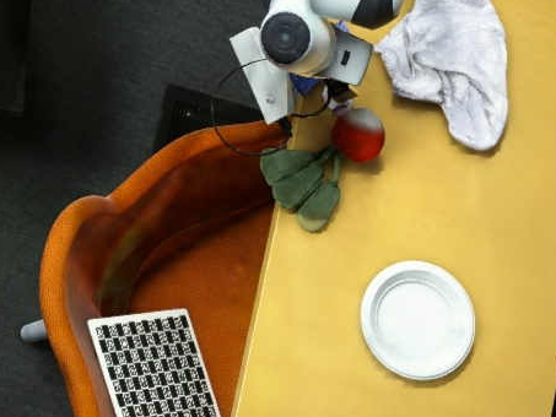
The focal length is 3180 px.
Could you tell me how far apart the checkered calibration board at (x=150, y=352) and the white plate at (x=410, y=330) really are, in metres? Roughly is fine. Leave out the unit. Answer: 0.4
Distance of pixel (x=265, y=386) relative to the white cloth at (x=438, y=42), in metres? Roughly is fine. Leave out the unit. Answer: 0.6
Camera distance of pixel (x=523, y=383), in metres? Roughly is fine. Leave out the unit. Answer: 4.6
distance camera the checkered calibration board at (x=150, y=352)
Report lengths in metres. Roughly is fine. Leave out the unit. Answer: 4.6
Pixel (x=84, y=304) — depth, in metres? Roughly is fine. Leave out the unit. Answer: 4.5
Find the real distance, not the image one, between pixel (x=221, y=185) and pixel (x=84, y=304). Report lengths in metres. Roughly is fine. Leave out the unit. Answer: 0.3
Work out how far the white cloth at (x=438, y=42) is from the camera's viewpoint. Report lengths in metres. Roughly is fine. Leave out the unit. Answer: 4.6
